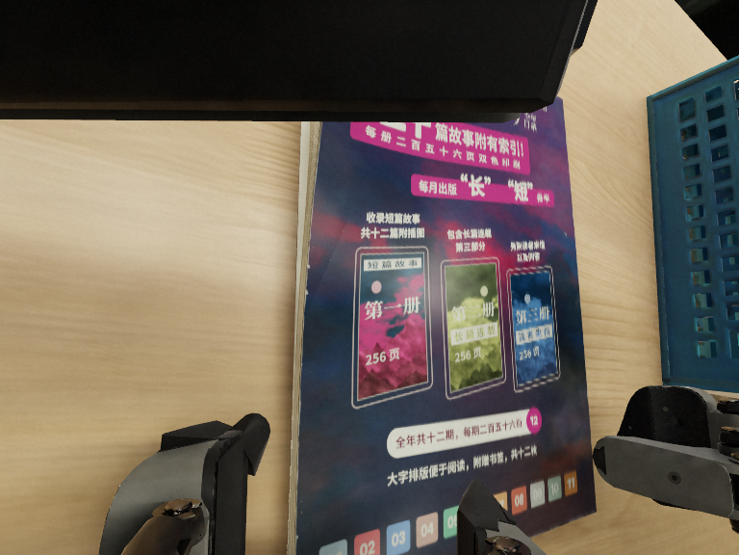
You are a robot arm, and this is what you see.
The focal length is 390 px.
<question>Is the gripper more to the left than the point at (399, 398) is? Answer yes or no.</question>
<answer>yes</answer>
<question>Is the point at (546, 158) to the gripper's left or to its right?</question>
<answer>right</answer>
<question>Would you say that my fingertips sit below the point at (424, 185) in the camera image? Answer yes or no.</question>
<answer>yes</answer>
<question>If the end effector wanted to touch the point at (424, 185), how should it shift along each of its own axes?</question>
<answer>right 3.0 cm, up 12.3 cm, forward 5.2 cm</answer>
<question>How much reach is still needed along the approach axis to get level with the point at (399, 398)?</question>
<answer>about 3.6 cm</answer>
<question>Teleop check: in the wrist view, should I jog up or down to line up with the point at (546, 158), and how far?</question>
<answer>up 15.8 cm</answer>
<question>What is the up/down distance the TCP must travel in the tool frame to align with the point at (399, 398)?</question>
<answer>up 2.6 cm</answer>
